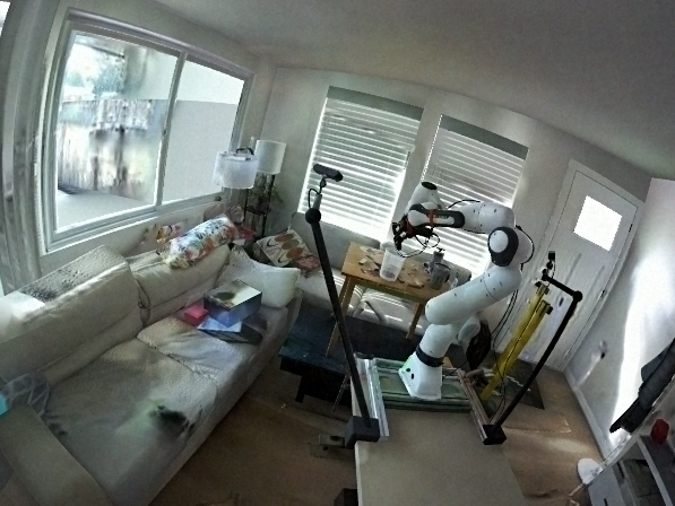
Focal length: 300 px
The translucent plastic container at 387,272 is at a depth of 1.44 m.
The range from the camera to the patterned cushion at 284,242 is 2.51 m.
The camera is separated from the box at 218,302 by 1.67 m.
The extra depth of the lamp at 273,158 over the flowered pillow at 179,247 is 0.96 m.
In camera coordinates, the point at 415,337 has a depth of 2.03 m.
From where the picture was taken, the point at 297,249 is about 2.60 m away.
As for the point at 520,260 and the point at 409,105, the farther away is the point at 409,105.
